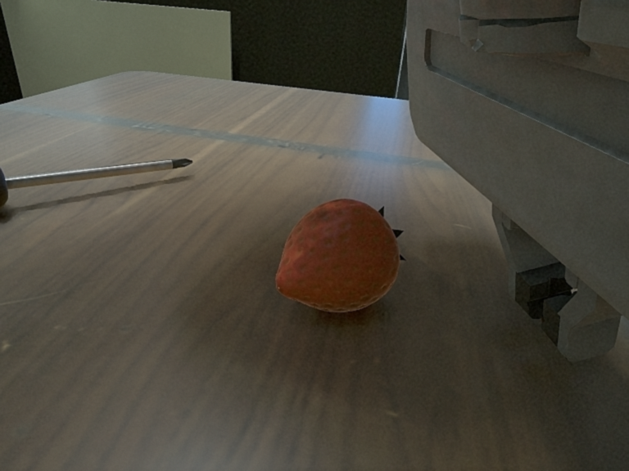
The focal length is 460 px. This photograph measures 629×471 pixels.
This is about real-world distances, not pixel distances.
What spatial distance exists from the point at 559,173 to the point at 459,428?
3.08 inches

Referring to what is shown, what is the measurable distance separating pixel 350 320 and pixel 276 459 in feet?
0.21

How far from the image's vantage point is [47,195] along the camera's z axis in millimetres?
257

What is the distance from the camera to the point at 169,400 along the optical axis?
0.456 feet

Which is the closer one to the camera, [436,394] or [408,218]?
[436,394]

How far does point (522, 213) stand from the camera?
0.14 m

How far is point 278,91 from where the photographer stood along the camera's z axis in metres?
0.53

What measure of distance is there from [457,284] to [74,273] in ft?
0.54

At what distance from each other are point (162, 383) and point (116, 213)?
128 mm

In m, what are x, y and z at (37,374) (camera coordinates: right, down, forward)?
(-0.087, 0.044, 0.144)

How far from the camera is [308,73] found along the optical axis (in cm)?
172.7

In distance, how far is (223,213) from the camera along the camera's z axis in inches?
9.88

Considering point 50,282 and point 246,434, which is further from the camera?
point 50,282

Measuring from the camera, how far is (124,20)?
163.1 centimetres

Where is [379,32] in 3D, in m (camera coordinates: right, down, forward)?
(0.229, -0.715, 1.613)

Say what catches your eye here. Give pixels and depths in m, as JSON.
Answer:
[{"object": "screwdriver", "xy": [3, 180], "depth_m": 0.226}]

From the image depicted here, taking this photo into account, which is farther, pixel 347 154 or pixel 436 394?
pixel 347 154

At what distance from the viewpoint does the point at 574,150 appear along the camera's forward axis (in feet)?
0.36
